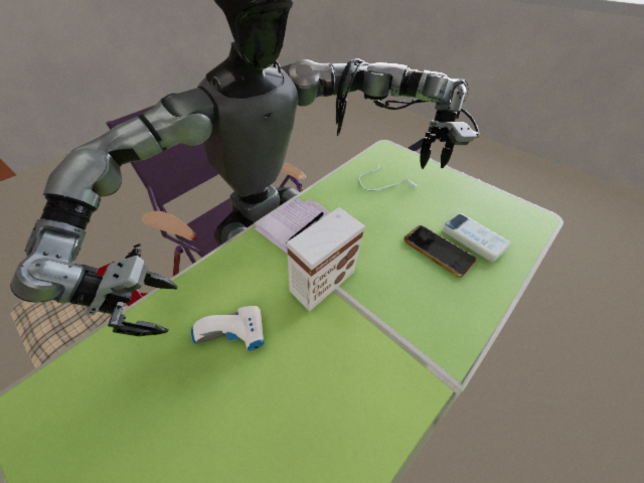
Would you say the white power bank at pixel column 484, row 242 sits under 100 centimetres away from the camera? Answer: Yes.
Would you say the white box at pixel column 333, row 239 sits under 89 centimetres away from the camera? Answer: Yes.
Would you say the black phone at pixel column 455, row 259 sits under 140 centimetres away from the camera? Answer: Yes.
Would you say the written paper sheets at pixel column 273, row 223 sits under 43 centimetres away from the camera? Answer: No.
